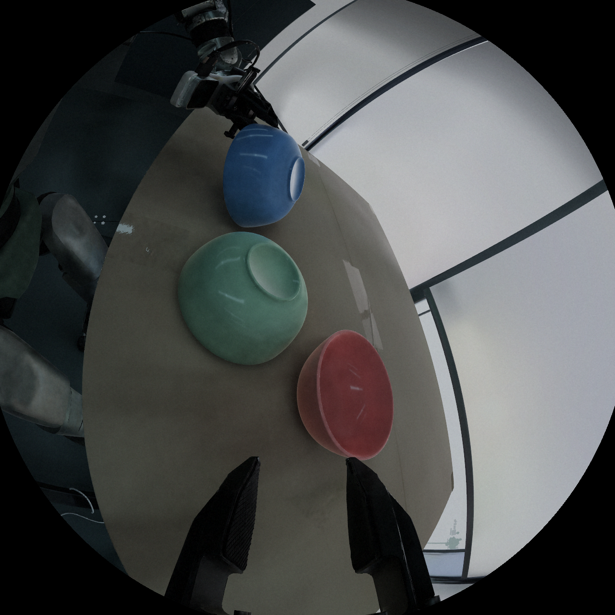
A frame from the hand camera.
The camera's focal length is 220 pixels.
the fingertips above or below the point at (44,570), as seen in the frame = above
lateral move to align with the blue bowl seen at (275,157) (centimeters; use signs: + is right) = -2.8
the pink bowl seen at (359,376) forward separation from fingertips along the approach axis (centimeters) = 17.4
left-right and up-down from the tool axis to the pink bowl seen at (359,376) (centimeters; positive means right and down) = [6.8, 5.7]
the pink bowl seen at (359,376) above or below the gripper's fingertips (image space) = above
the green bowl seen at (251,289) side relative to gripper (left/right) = left
